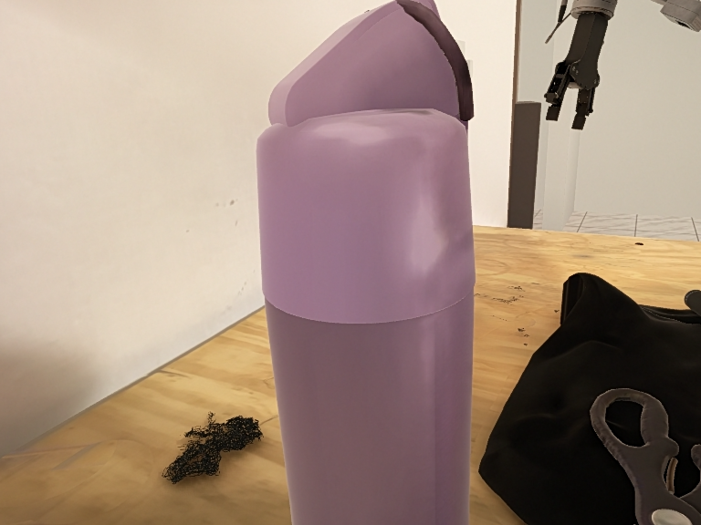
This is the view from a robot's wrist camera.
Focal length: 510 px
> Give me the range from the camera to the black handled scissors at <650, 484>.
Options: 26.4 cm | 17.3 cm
26.4 cm
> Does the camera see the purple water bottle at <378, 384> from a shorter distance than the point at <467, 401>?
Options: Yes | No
Yes
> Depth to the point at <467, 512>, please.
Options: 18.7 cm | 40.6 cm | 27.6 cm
18.7 cm
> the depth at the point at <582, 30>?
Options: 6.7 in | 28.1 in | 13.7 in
28.1 in
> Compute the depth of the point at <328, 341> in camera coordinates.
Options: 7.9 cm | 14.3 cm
14.3 cm
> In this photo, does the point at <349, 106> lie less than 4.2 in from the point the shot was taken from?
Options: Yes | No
No
